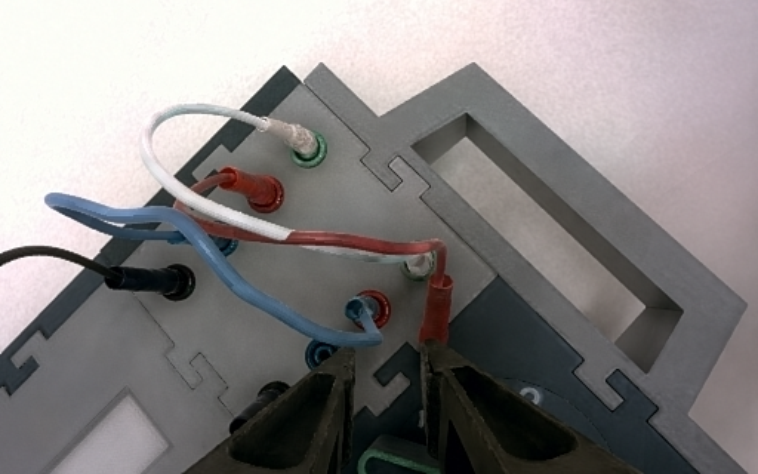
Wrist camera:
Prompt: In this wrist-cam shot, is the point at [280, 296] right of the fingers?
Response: no

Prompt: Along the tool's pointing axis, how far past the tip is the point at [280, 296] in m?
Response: 0.046 m

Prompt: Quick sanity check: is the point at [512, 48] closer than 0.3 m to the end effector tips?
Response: yes

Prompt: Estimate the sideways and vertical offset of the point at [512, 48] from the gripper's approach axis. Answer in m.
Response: right 0.069 m, up 0.073 m

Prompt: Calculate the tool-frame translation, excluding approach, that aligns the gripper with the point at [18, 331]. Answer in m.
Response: left 0.213 m, down 0.079 m

